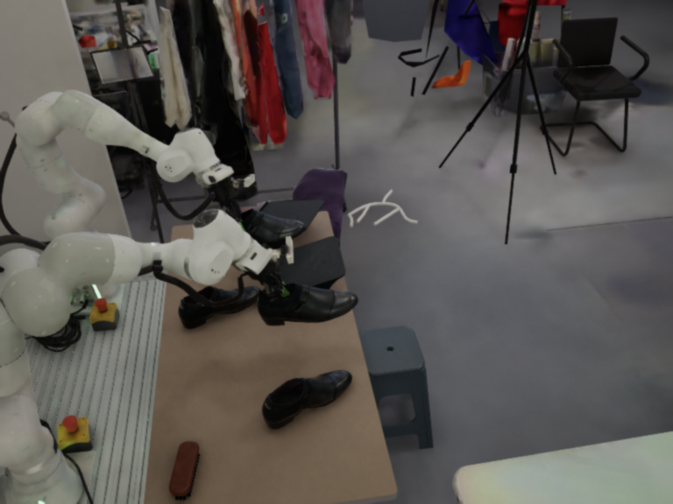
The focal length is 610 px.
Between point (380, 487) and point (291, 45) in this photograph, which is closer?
point (380, 487)

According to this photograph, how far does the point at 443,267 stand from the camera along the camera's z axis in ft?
11.347

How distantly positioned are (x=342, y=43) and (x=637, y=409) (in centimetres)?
228.7

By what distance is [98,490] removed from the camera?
1.601 metres

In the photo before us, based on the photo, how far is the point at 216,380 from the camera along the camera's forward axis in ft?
5.629

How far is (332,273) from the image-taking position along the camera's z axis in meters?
1.899

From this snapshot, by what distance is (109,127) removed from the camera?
175.8 centimetres

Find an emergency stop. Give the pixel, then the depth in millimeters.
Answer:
[76, 432], 1674 millimeters

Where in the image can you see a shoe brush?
(183,471)

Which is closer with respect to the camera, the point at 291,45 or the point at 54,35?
the point at 54,35

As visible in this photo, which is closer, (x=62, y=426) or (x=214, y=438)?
(x=214, y=438)

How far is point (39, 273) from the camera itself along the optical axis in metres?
1.196

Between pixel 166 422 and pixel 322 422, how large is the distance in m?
0.413

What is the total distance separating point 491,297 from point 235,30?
1900 mm

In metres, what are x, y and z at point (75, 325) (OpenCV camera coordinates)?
(-0.872, 0.248, 2.032)

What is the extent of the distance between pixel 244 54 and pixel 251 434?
2088 mm

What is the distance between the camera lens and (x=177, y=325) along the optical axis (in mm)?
1888

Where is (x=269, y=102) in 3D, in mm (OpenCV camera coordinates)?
(-357, -795, 3232)

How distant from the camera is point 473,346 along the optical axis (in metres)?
2.978
